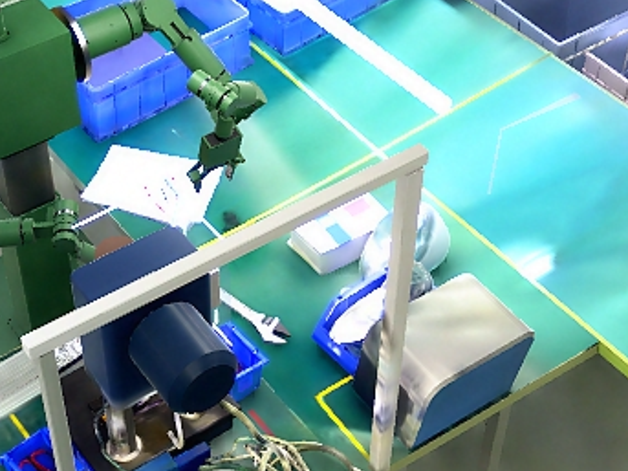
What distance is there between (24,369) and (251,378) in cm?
53.3

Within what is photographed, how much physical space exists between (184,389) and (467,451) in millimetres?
1706

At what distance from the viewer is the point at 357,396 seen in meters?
3.03

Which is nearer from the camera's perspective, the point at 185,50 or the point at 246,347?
the point at 246,347

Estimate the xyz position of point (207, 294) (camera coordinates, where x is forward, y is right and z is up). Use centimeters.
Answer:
(256.1, -20.7, -11.4)

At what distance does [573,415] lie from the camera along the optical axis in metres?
4.01

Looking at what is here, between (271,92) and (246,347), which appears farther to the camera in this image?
(271,92)

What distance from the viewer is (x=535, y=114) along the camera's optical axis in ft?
12.10

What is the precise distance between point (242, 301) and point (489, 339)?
0.66 metres

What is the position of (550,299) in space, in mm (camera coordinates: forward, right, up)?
(3241, 573, -156)

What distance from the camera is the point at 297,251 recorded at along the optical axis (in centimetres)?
333.3

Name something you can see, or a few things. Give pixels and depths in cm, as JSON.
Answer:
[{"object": "blue bin", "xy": [350, 367], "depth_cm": 303.0}]

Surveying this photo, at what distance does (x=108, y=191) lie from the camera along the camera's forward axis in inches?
136.80

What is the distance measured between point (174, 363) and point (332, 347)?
2.410ft

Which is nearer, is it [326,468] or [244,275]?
[326,468]

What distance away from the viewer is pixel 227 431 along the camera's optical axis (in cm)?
295.3

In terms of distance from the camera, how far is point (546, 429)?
397.2cm

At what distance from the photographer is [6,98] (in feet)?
9.97
